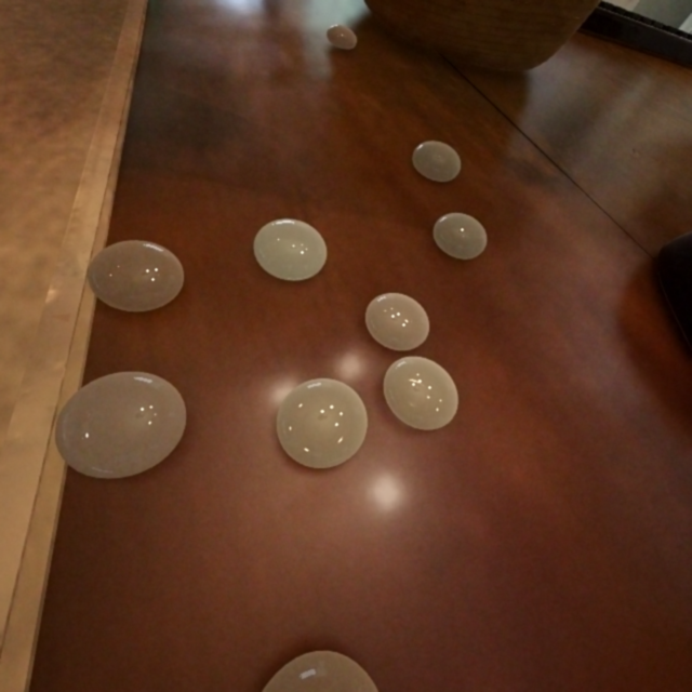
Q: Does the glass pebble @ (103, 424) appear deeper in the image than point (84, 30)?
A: No
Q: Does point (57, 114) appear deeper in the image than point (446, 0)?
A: No
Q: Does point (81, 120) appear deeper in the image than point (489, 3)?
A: No
